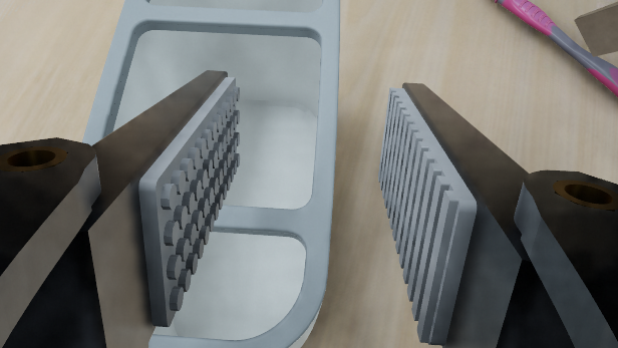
Question: Which one is less deep in the scene, the point at (50, 83) or the point at (257, 55)?
Answer: The point at (257, 55)

Question: So how far is the point at (505, 28) from the pink toothbrush at (588, 61)?
Answer: 0.054 meters

Question: What's the depth to the pink toothbrush at (588, 61)?
Answer: 0.282 meters

Question: Range to the point at (505, 28)?
Answer: 0.304 meters

Question: What is the distance between the camera and the point at (450, 50)?
Answer: 0.297 meters

